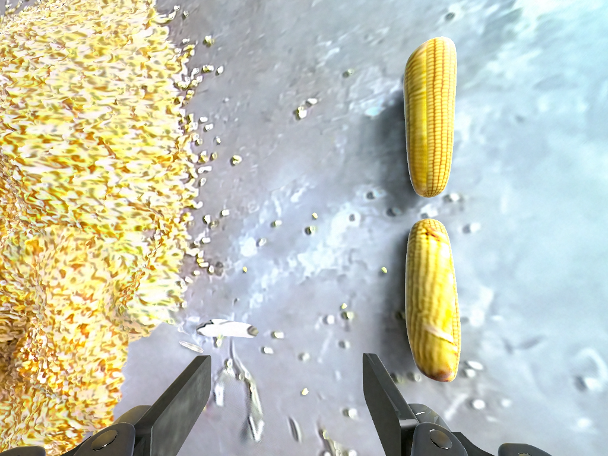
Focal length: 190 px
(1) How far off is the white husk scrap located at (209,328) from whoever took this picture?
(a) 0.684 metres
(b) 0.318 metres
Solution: b
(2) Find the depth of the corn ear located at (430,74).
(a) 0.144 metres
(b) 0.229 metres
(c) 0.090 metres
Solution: b
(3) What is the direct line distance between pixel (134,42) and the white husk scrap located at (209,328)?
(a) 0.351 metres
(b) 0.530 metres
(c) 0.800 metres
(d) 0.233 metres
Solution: b
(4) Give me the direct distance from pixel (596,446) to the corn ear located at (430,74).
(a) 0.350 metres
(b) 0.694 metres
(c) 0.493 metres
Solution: c
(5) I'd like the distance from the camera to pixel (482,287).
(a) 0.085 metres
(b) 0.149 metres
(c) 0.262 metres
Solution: c
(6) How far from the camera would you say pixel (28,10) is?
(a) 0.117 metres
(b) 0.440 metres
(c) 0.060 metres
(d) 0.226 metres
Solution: b
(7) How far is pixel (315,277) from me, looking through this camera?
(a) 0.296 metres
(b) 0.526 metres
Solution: a
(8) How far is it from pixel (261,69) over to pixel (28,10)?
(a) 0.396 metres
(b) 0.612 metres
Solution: b
